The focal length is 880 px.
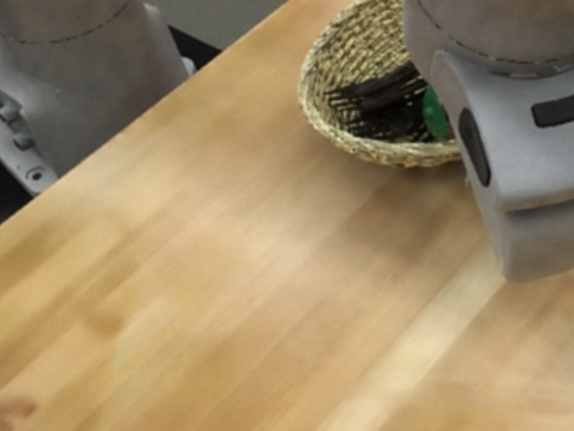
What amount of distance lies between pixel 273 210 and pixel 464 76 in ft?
0.794

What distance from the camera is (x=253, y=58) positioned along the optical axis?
66.0 cm

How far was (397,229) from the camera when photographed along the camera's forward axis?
53.9cm

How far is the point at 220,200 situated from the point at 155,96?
0.566 ft

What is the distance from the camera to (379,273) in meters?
0.520

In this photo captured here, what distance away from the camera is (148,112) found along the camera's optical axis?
2.094 feet

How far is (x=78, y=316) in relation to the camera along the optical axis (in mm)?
534

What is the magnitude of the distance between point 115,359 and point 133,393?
0.026 m

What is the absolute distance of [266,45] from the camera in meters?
0.667

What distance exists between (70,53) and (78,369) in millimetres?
249

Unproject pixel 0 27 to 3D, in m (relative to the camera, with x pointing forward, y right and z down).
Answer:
(0.645, -0.200, -0.132)

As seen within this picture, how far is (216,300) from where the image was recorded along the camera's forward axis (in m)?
0.526

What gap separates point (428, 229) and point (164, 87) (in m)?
0.285

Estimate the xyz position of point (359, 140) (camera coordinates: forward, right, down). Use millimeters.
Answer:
(517, 43, -44)

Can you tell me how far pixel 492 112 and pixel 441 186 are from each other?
218mm

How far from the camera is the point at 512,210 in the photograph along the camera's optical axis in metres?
0.361

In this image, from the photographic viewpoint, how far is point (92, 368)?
509 millimetres

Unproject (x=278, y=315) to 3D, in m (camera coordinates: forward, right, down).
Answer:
(0.512, -0.004, 0.058)
